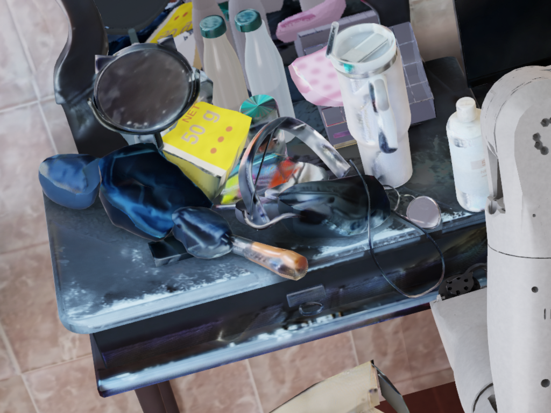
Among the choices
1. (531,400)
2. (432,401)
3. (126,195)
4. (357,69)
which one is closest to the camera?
(531,400)

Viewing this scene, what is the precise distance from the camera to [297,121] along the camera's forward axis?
102.71 inches

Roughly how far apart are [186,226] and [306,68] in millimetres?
341

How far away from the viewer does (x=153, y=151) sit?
266.4cm

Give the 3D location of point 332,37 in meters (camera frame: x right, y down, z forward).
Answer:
(0.084, -0.250, 2.451)

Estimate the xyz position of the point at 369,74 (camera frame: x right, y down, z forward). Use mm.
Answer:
(141, -197, 2468)

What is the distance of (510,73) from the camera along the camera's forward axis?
1.87 meters

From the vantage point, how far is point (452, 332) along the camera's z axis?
88.81 inches

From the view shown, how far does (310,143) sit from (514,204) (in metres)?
0.84

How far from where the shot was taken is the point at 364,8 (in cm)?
274.6

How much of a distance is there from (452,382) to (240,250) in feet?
3.22

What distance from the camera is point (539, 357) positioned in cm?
187.0

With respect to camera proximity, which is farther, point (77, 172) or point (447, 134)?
point (77, 172)

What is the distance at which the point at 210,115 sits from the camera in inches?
104.88

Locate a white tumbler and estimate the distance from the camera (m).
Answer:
(386, 130), 2.478 m

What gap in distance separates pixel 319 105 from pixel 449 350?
598 mm

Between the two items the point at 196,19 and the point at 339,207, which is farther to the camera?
the point at 196,19

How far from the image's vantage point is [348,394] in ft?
9.09

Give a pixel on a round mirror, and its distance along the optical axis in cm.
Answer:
[141,106], 259.7 cm
